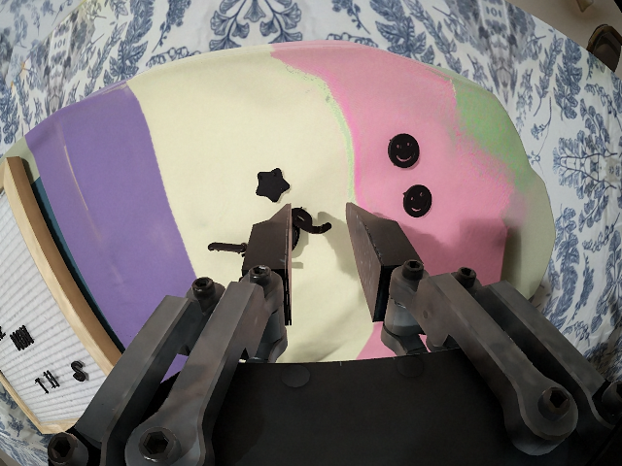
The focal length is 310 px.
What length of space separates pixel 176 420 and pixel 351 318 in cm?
16.2

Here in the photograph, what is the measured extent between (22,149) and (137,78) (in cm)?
11.9

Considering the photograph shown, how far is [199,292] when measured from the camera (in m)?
0.06

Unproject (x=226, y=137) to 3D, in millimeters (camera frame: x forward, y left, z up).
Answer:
(145, 42, 48)

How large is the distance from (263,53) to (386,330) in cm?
13.9

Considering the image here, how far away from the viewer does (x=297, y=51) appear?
13.9 centimetres

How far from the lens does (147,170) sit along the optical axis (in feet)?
0.49

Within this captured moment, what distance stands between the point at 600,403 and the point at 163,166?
18.5 centimetres

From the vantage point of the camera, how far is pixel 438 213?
0.17 metres

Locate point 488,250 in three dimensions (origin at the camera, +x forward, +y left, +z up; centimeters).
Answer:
(20.2, -13.1, -1.3)

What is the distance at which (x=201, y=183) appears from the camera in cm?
14.9

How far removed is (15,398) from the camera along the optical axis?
0.20 metres

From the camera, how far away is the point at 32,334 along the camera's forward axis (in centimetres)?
17.7

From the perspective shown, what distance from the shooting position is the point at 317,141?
14.8 centimetres

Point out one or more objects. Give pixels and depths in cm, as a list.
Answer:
- black bar (231, 247): 15.0 cm
- black star (274, 190): 15.0 cm
- black smiley (423, 202): 16.4 cm

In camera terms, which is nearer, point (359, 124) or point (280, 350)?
point (280, 350)

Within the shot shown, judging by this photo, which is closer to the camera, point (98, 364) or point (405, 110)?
point (405, 110)
